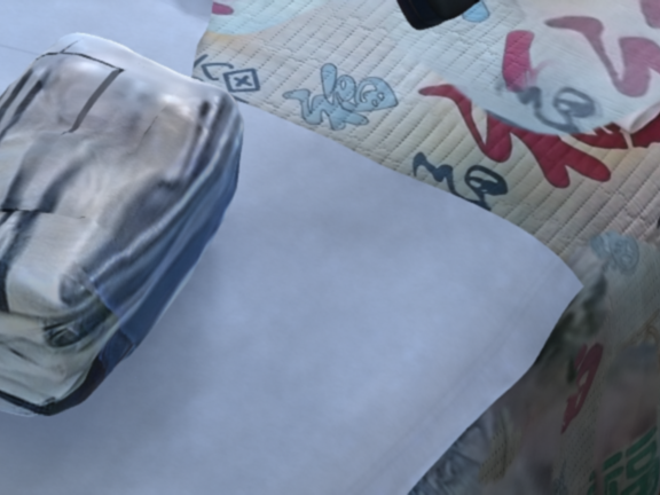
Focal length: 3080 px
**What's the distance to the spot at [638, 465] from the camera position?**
2.36 m

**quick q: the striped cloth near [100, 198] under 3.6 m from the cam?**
yep

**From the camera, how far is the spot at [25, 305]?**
1.93 m

